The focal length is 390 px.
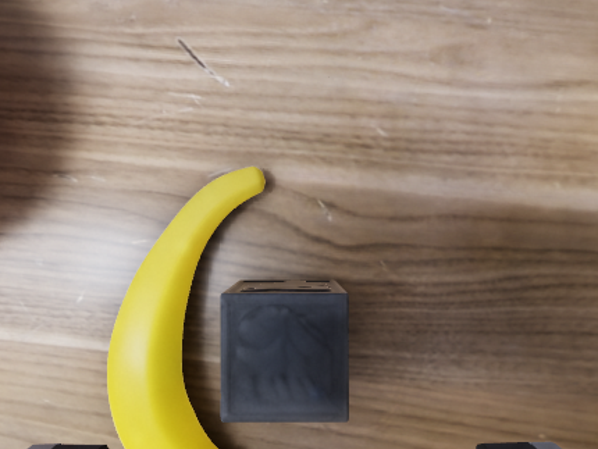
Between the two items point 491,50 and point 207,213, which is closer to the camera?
point 207,213

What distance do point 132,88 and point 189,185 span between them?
63 millimetres

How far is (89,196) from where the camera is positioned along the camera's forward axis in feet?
0.708

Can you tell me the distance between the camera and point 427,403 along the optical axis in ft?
0.700

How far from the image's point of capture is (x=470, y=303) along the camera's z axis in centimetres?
21.6

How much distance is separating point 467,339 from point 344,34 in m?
0.185

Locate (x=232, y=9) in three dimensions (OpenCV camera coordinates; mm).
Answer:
(-37, -119, 221)

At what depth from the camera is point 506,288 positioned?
21.7cm

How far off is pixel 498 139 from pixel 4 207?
11.00 inches

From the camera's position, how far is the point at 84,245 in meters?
0.215

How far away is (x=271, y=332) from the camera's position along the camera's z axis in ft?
0.525

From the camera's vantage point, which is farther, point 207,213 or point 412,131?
point 412,131

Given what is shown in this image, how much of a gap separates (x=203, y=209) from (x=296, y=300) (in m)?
0.072

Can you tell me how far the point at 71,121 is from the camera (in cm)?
21.7

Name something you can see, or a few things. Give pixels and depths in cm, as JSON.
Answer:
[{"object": "banana", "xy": [143, 409], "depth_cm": 17.8}, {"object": "dark grey cube", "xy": [274, 382], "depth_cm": 15.9}]

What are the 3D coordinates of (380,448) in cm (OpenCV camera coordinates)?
(4.6, 12.7, 21.2)

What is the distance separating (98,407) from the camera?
0.211 meters
